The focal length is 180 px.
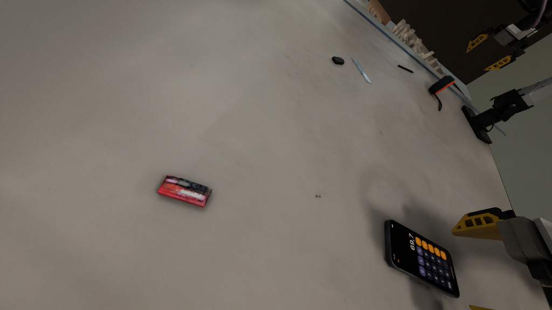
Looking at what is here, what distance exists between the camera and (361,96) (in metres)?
0.50

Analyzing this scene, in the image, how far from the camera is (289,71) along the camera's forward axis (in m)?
0.41

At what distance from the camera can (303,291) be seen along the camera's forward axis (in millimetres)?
216

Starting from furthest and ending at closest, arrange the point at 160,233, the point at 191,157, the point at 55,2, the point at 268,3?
1. the point at 268,3
2. the point at 55,2
3. the point at 191,157
4. the point at 160,233

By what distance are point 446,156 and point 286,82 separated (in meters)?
0.54

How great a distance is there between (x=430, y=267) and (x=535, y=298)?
0.35 meters

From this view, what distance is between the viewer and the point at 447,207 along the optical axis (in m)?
0.42

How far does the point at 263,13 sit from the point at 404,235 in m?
0.60

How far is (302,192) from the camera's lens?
0.28 metres

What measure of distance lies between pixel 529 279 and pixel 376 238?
18.55 inches

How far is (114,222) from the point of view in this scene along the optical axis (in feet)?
0.58

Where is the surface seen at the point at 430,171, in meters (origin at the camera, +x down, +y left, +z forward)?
(0.042, -0.396, 0.468)

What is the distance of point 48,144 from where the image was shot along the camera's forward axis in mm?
182

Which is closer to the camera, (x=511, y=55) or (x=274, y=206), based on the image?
(x=274, y=206)

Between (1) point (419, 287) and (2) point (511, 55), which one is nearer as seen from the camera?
(1) point (419, 287)

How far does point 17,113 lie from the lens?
0.602 feet

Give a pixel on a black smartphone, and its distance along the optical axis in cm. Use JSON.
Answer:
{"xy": [422, 264], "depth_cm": 29.8}

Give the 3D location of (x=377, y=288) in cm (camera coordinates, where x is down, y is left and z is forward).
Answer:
(18.8, -14.3, 25.7)
